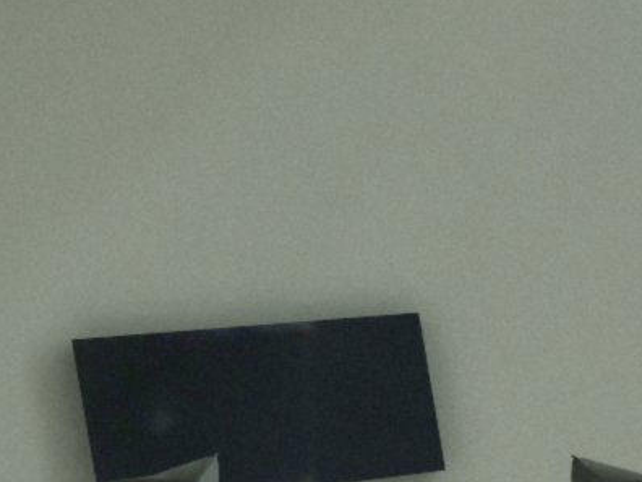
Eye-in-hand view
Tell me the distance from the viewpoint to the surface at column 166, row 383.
Looks like 15.9 inches.
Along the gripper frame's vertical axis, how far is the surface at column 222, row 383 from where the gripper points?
The up/down move of the end effector in its own frame that lines it up with the surface at column 222, row 383 is 1.1 inches down.
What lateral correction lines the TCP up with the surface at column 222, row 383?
It comes to 1.6 inches to the left.
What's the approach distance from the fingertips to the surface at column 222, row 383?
6.7 inches ahead.
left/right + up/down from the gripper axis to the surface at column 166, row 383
The gripper should go 2.2 inches to the left and 1.1 inches down.
